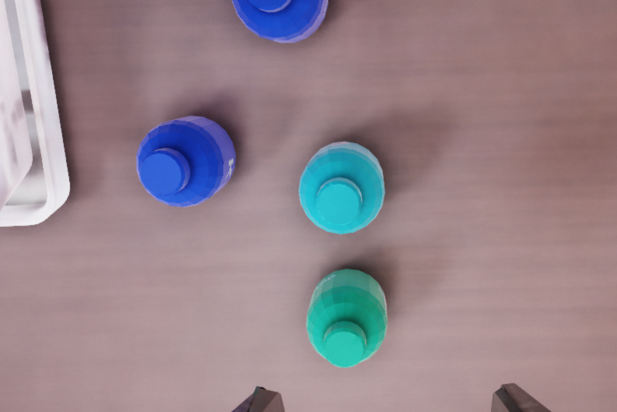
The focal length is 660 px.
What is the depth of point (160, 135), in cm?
19.2
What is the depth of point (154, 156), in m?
0.18
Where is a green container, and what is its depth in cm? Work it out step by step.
Location: (352, 288)
Edge pixels: (308, 310), (387, 319)
Size in the image = √((387 - 308)² + (319 - 310)²) = 80 px
True size ≈ 2.6 cm
Distance = focal length × true size / size in the image = 660 × 2.6 / 80 = 21.4 cm
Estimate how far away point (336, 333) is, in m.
0.20
